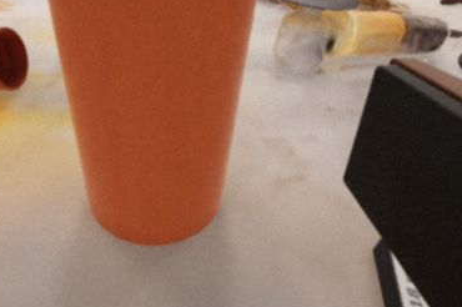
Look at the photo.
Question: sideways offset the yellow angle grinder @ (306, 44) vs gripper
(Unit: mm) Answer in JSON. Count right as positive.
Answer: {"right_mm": 158}

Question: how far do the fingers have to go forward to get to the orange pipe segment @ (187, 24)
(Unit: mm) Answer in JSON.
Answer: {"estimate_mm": 89}

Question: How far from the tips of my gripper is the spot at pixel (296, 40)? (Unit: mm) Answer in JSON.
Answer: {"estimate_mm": 393}

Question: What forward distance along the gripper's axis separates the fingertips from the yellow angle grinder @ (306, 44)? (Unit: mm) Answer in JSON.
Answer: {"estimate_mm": 352}

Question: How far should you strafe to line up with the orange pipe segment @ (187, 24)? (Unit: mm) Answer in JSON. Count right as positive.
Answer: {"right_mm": 6}

